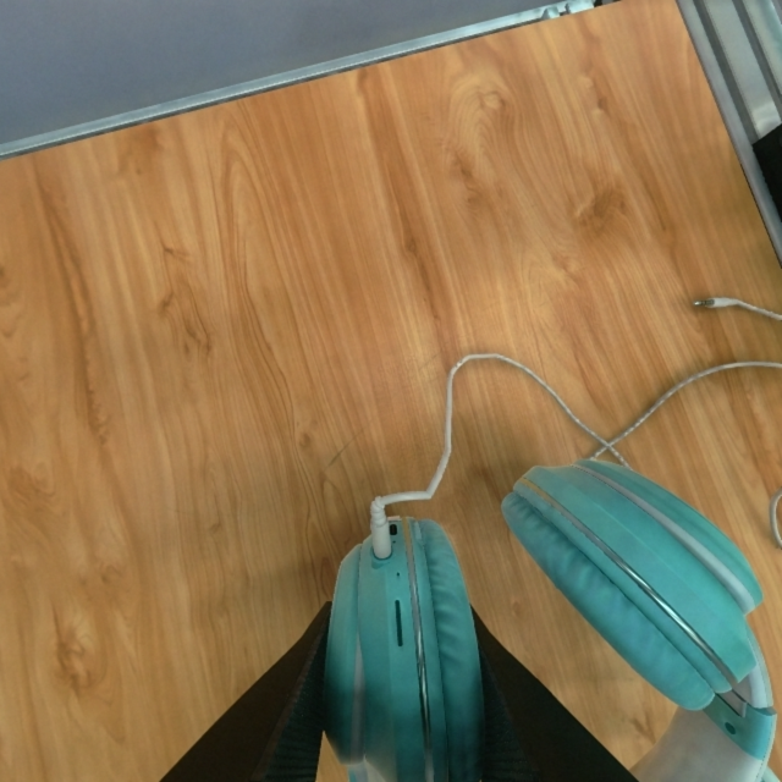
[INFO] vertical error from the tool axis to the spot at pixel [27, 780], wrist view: 5 in down
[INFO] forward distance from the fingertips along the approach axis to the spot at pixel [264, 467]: 3 in
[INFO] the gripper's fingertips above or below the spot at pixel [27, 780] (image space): above
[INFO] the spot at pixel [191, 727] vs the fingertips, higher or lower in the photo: lower
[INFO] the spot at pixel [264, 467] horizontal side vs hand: left
